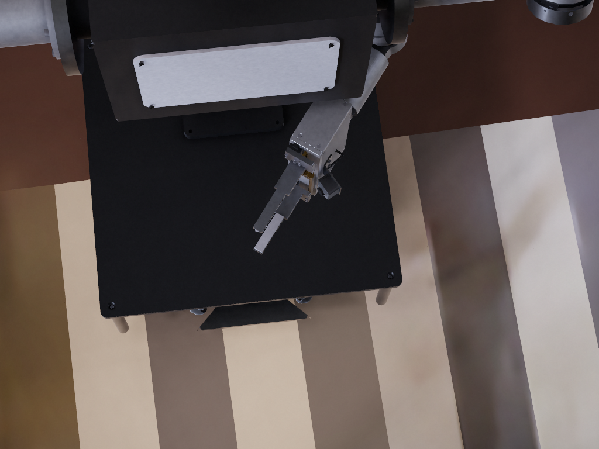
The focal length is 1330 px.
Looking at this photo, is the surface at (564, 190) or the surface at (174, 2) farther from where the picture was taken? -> the surface at (564, 190)
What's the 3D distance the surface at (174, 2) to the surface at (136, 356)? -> 1.25 m
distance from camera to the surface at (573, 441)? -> 2.45 m
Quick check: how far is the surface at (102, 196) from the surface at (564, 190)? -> 0.92 m
